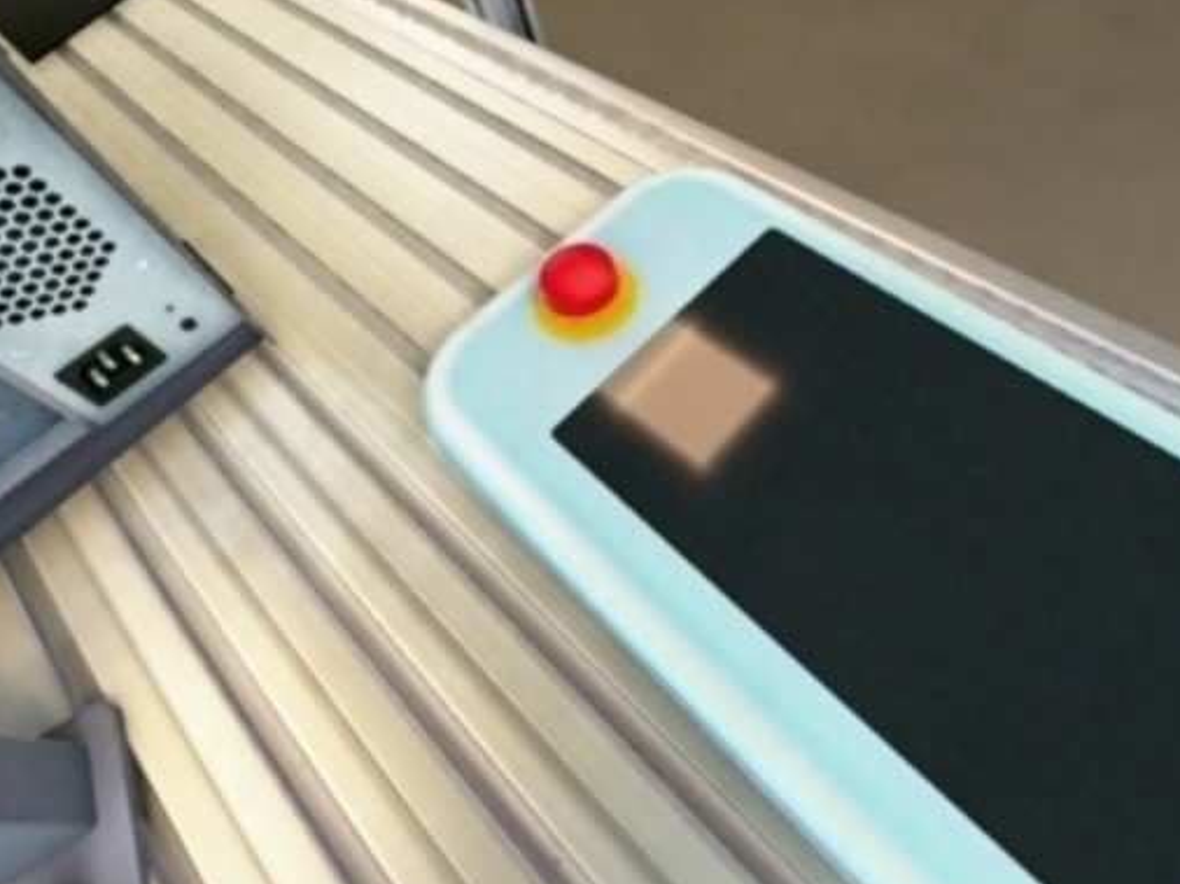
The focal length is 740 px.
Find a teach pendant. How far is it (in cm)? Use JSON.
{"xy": [1050, 808], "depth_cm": 15.9}
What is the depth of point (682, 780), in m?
0.219
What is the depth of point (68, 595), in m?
0.277
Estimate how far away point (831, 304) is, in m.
0.240
